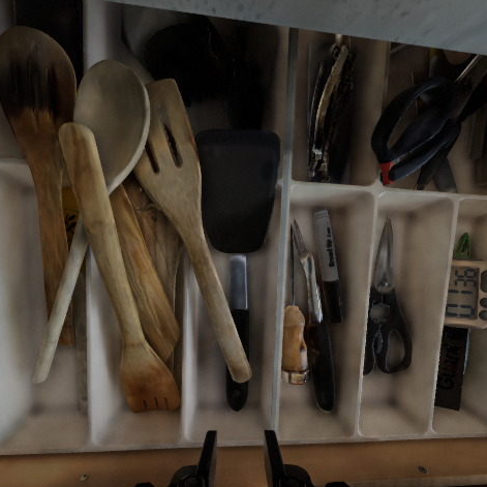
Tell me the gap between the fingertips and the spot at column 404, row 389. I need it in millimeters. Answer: approximately 250 millimeters
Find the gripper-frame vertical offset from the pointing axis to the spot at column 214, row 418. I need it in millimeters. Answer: 42 millimeters down
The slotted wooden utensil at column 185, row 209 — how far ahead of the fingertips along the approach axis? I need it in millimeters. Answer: approximately 22 millimeters
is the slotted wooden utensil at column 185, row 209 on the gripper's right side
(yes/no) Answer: no
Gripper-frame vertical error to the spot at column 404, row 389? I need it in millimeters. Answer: 16 millimeters down
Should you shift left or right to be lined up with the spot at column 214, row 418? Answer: left
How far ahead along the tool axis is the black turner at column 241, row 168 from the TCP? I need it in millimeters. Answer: approximately 22 millimeters
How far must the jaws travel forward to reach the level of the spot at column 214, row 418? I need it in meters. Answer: approximately 0.115 meters
